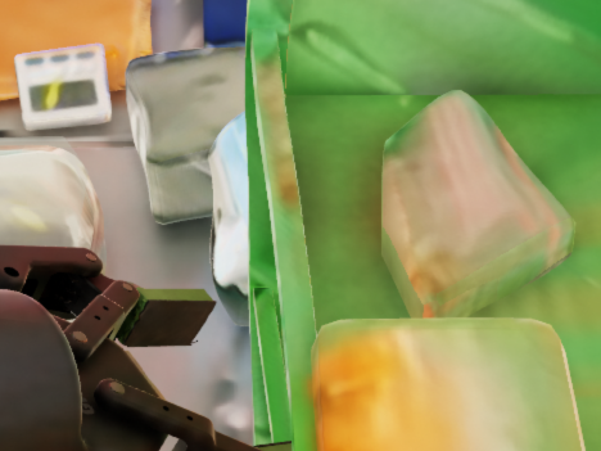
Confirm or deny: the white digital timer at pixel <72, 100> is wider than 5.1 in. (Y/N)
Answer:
N.
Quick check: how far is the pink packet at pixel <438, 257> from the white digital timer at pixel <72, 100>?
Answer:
Somewhere around 22.9 in.
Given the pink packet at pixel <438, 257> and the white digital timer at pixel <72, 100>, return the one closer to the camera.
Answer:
The pink packet is the nearer one.
